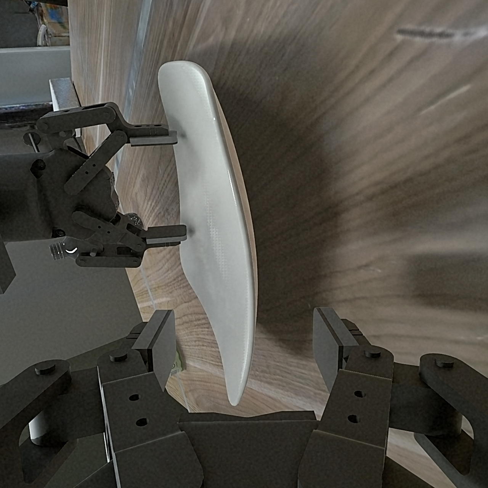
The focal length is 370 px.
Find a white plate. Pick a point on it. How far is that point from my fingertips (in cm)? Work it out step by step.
Where the fingertips would meet: pixel (244, 332), depth ≈ 15.2 cm
White plate: pixel (214, 268), depth ≈ 32.9 cm
Ahead = object depth - fingertip depth = 32.9 - 15.2 = 17.7 cm
Right of the fingertips ≈ -2.6 cm
Down from the fingertips ≈ -1.5 cm
Distance = √(ahead² + right² + down²) = √(17.7² + (-2.6)² + (-1.5)²) = 18.0 cm
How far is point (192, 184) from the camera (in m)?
0.34
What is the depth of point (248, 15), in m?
0.20
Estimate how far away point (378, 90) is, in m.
0.15
